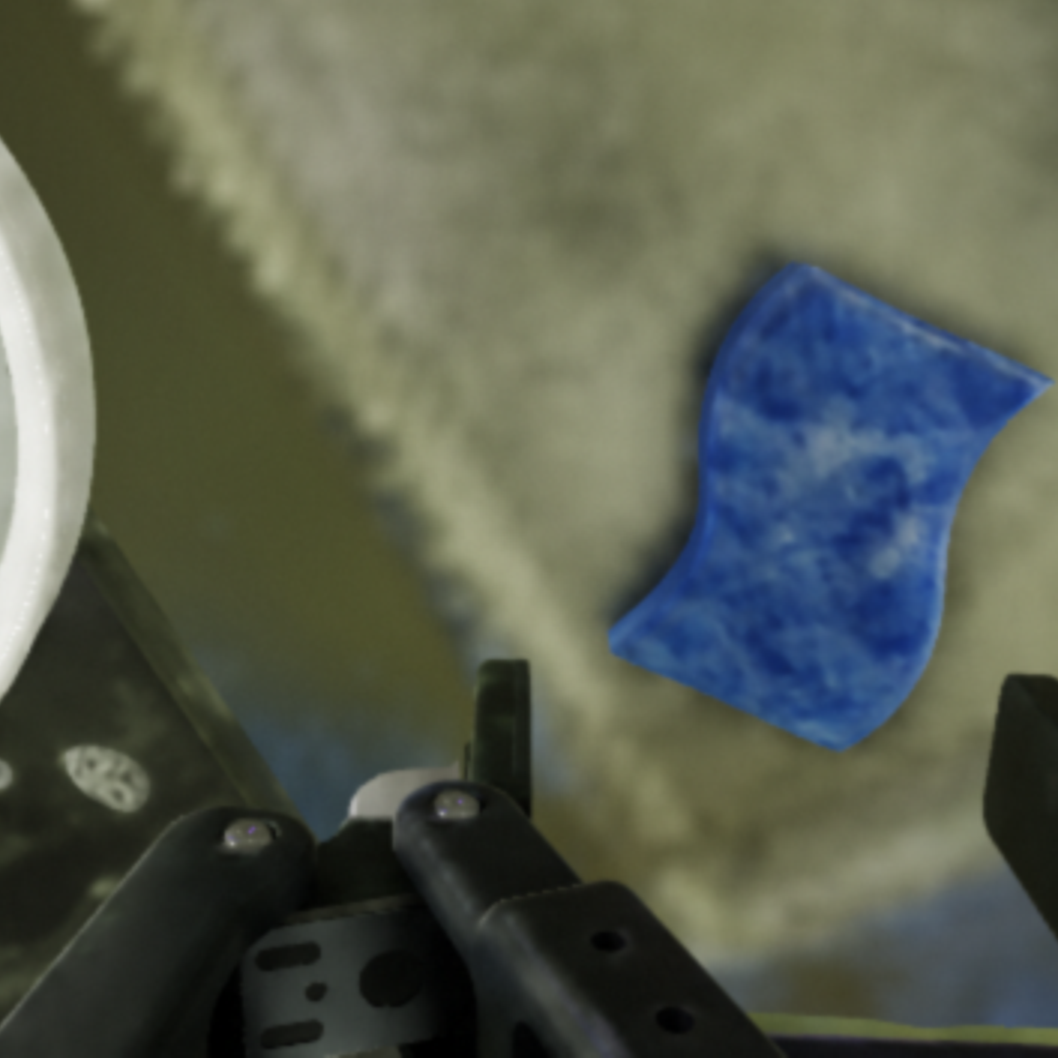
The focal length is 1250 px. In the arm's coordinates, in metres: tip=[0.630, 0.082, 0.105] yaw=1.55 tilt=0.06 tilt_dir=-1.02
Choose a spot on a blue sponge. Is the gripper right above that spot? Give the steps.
Blue sponge: pixel (753, 591)
Where the gripper would land: (674, 422)
Gap right in the image ≈ 0.021 m
Gap up in the image ≈ -0.039 m
Image right, in the arm's axes = (cos(yaw), sin(yaw)) = (cos(1.55), sin(1.55)) = (0.021, 1.000)
Image up, in the arm's axes = (-sin(yaw), cos(yaw)) = (-1.000, 0.021)
Move = gap right * image right + gap up * image up = 0.021 * (0.021, 1.000) + (-0.039) * (-1.000, 0.021) = (0.039, 0.020) m
Target = tip + move = (0.630, 0.082) + (0.039, 0.020) = (0.669, 0.102) m
Distance to move = sqrt(0.039^2 + 0.020^2) = 0.044 m
Lined up (within 0.02 m)? 0.044 >= 0.02, so no
